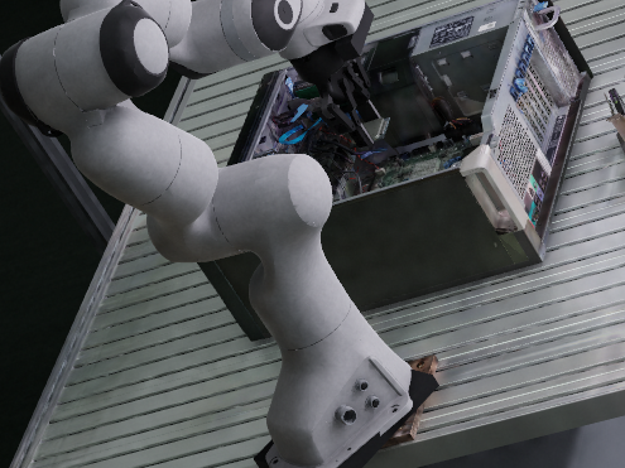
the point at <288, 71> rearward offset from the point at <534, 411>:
0.7m
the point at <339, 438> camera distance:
4.1m
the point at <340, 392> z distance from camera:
4.1m
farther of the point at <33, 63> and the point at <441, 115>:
The point at <441, 115>
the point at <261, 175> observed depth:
4.0m
